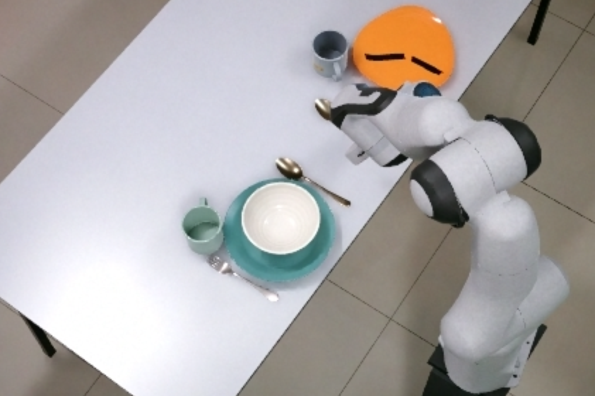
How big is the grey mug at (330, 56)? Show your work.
Real size ≈ 11.1 cm
Opposite edges: (330, 30), (330, 77)
Apparent size = 77 − 30 = 47 px
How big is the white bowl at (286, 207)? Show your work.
Real size ≈ 17.1 cm
Opposite edges: (242, 218), (320, 218)
Apparent size = 320 − 242 = 78 px
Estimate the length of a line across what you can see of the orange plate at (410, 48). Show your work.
Real size ≈ 24.4 cm
Opposite edges: (351, 51), (453, 44)
Apparent size = √((453 − 351)² + (51 − 44)²) = 102 px
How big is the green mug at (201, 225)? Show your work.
Real size ≈ 11.0 cm
Opposite edges: (192, 206), (214, 251)
Apparent size = √((214 − 192)² + (251 − 206)²) = 50 px
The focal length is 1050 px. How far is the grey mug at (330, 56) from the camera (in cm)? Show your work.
Distance from the camera = focal length × real size / apparent size = 1050 × 11.1 / 47 = 248.0 cm
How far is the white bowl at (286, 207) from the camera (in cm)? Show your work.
Distance from the camera = focal length × real size / apparent size = 1050 × 17.1 / 78 = 230.2 cm
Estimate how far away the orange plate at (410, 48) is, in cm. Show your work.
Distance from the camera = focal length × real size / apparent size = 1050 × 24.4 / 102 = 251.2 cm
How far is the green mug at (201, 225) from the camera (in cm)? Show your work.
Distance from the camera = focal length × real size / apparent size = 1050 × 11.0 / 50 = 231.0 cm
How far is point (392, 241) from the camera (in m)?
3.123
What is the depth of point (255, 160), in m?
2.405
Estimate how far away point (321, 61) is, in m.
2.430
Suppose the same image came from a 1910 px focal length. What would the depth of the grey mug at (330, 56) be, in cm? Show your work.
Distance from the camera = focal length × real size / apparent size = 1910 × 11.1 / 47 = 451.1 cm
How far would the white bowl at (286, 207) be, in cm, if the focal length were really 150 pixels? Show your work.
Distance from the camera = focal length × real size / apparent size = 150 × 17.1 / 78 = 32.9 cm
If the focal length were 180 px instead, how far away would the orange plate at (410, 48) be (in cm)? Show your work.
Distance from the camera = focal length × real size / apparent size = 180 × 24.4 / 102 = 43.1 cm
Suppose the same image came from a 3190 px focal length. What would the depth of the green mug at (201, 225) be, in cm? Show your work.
Distance from the camera = focal length × real size / apparent size = 3190 × 11.0 / 50 = 701.8 cm
